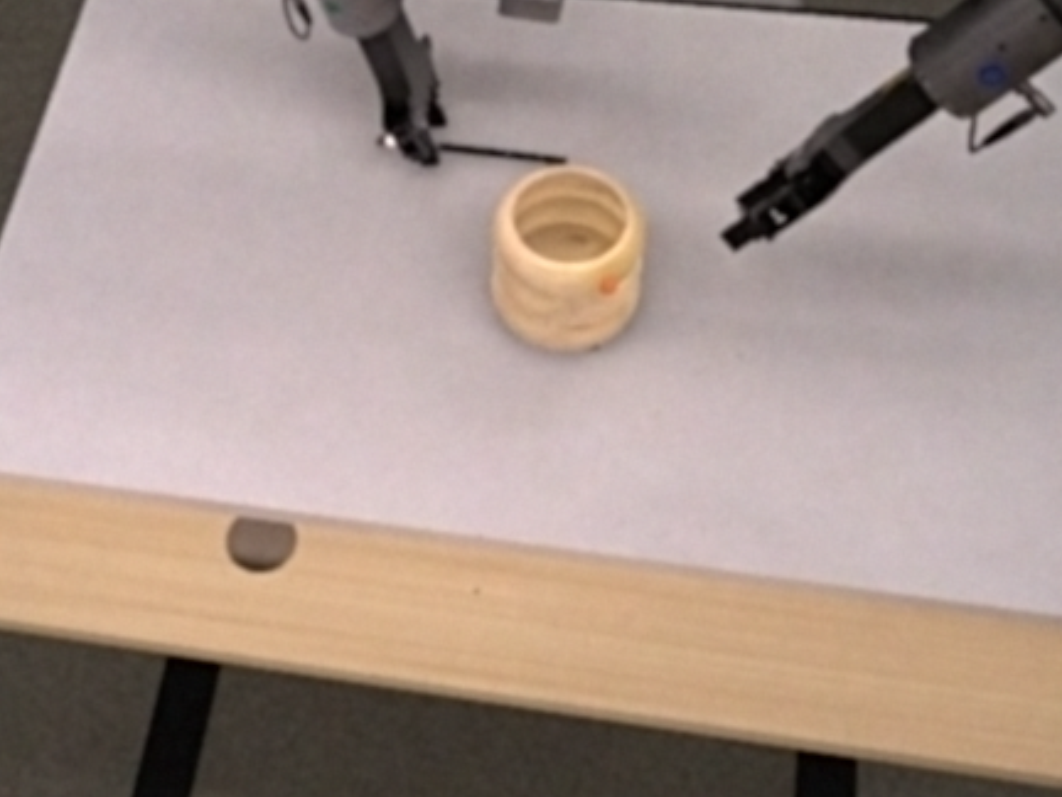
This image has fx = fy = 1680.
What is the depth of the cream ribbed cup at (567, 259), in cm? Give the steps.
True size ≈ 12.9 cm
Edges: (567, 164), (567, 349)
Apparent size = 349 - 164 = 185 px
Distance from the camera = focal length * true size / apparent size = 1680 * 12.9 / 185 = 117.1 cm
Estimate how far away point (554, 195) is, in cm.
119.5
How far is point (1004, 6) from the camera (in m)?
0.89
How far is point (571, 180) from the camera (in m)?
1.19
